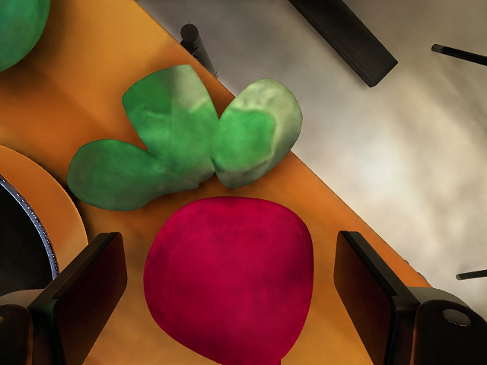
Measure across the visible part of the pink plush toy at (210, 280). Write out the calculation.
Physical span ~ 5.8 cm
Edge pixels: (143, 280), (313, 280)
Span in pixels = 313 - 143 = 170 px
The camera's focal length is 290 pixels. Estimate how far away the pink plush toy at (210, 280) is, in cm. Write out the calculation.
Depth = focal length * physical span / span in pixels = 290 * 5.8 / 170 = 9.9 cm
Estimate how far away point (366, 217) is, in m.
0.729
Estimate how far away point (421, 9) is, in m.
0.646
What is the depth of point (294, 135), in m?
0.110
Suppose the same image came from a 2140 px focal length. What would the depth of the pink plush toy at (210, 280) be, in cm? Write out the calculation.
Depth = focal length * physical span / span in pixels = 2140 * 5.8 / 170 = 73.0 cm
